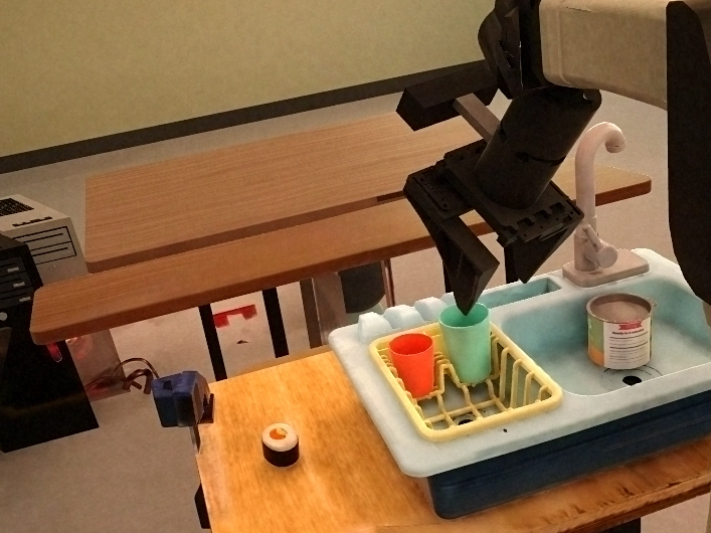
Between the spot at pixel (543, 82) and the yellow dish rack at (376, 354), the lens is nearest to the spot at pixel (543, 82).
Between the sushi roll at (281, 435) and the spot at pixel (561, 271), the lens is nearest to the sushi roll at (281, 435).
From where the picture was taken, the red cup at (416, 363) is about 31.0 inches away.
